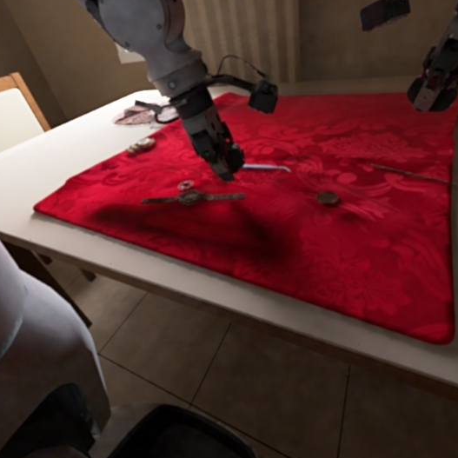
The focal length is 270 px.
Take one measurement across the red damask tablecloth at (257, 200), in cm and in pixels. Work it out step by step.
Physical size ≈ 73.6 cm
Endpoints: (62, 184), (450, 217)
Apparent size = √((450 − 62)² + (217 − 184)²) = 389 px
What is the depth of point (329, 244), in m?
0.363
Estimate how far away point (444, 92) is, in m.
0.374
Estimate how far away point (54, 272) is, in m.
1.548
